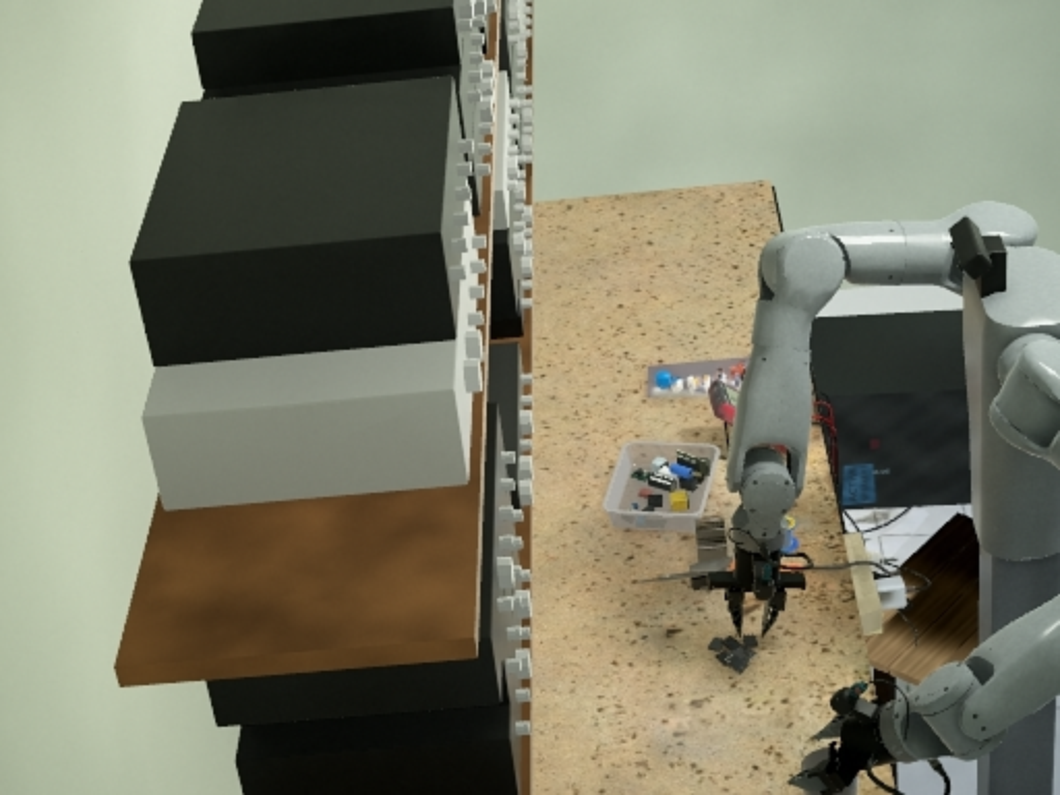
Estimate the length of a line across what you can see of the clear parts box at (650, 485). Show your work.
Physical size: about 16.9 cm
Endpoints: (609, 483), (709, 488)
Apparent size = sqrt((709 - 609)^2 + (488 - 483)^2) = 100 px
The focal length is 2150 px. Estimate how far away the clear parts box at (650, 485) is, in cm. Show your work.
Distance from the camera = focal length * physical size / apparent size = 2150 * 16.9 / 100 = 363.4 cm
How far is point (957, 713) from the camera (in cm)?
247.6
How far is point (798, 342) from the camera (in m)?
3.018
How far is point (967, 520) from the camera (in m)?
3.915
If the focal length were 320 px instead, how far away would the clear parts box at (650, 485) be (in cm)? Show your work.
Distance from the camera = focal length * physical size / apparent size = 320 * 16.9 / 100 = 54.1 cm
